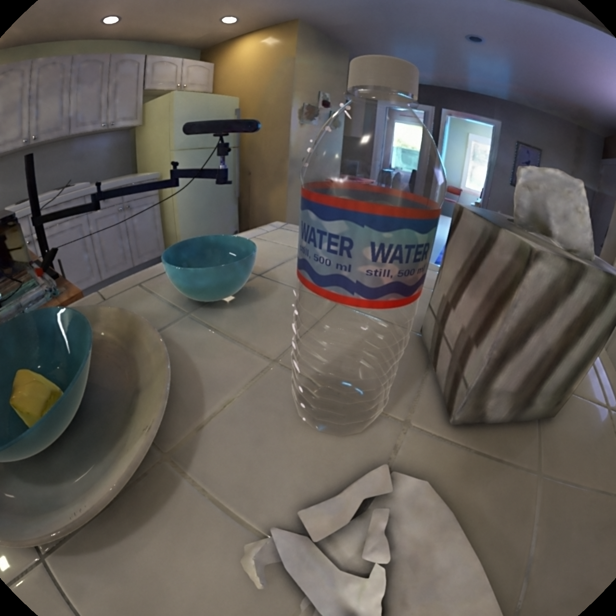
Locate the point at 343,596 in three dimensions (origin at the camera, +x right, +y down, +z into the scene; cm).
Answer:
(1.5, 12.4, 7.5)

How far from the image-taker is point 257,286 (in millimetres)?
324

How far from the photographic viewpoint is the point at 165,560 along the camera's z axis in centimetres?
8.6

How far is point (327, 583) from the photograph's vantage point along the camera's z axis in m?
0.082

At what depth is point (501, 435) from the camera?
0.518ft

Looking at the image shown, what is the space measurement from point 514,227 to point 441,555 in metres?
0.187

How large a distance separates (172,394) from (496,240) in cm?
23.5

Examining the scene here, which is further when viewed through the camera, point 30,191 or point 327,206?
point 30,191

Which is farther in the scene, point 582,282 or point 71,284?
point 71,284

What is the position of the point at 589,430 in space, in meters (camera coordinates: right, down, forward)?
(0.252, 0.110, 0.145)

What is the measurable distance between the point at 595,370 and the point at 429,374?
251 mm

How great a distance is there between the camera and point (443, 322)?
0.209 meters

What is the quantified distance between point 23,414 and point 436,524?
0.771 ft

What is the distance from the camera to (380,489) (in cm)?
11.7

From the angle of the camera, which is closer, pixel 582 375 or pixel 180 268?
pixel 582 375

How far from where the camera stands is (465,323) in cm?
17.1

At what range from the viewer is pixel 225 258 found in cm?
32.7
